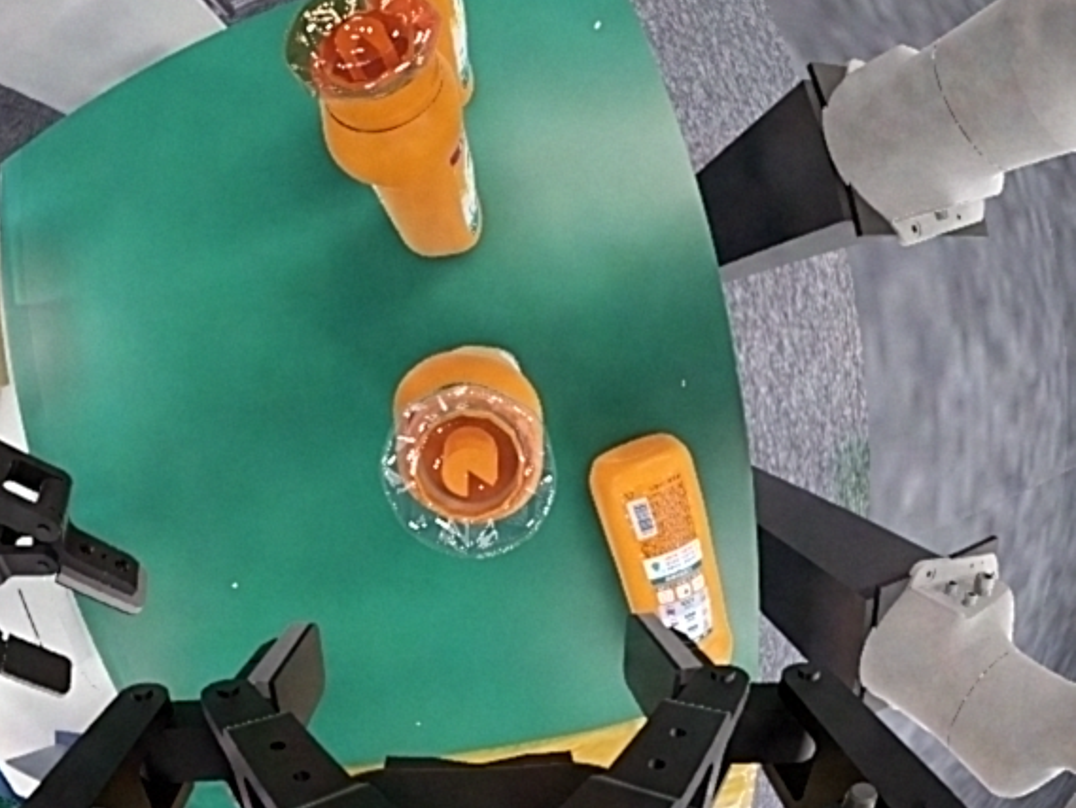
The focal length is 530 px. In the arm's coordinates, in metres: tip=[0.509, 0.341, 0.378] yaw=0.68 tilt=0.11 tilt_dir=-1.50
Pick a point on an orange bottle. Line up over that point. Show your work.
Orange bottle: at (677, 570)
Spot straight below the gripper: (489, 448)
Offset right in the picture ~ 0.155 m
Offset up in the picture ~ -0.093 m
Picture right, in the arm's axes = (cos(yaw), sin(yaw)) = (cos(0.68), sin(0.68)) = (0.778, 0.629)
Picture up, in the arm's axes = (-sin(yaw), cos(yaw)) = (-0.629, 0.778)
Move = offset right * picture right + offset up * picture up = 0.155 * (0.778, 0.629) + (-0.093) * (-0.629, 0.778) = (0.179, 0.025) m
New position = tip + move = (0.509, 0.341) + (0.179, 0.025) = (0.688, 0.366) m
Length of the move = sqrt(0.179**2 + 0.025**2) = 0.181 m
Lined up before moving (within 0.02 m)? 0.181 >= 0.02, so no
